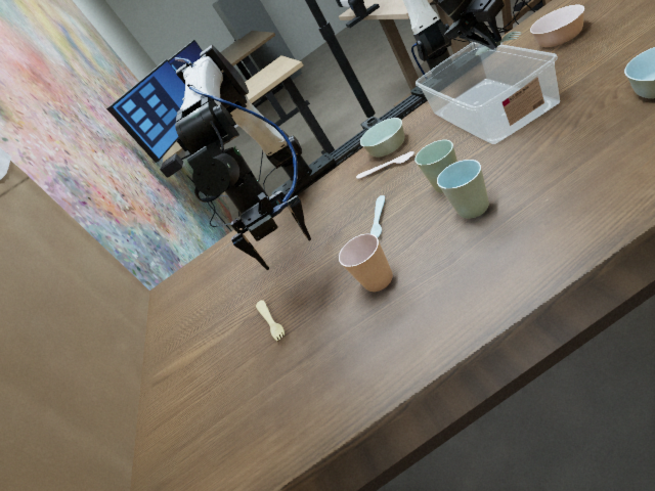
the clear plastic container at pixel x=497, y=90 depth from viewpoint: 103.6 cm
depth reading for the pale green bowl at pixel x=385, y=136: 116.2 cm
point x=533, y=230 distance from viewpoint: 67.3 cm
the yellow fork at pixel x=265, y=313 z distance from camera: 87.0 cm
